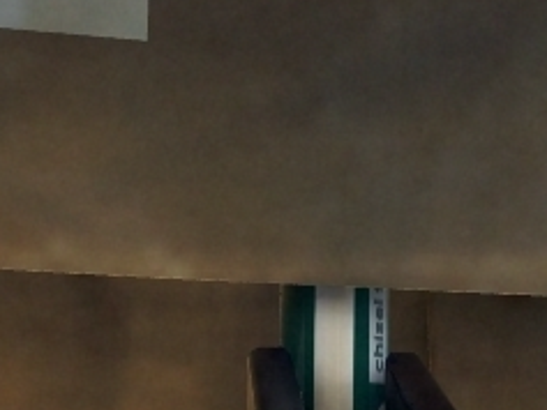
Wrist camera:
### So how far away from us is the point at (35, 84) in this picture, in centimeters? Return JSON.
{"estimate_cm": 12.0}

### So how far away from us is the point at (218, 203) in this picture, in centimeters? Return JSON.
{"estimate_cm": 14.0}

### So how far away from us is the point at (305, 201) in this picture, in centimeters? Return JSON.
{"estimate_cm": 13.9}

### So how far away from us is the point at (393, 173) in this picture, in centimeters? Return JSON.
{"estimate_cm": 13.5}

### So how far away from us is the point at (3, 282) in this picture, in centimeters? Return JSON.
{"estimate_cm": 23.4}

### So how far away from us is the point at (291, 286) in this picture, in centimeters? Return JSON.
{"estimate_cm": 16.9}

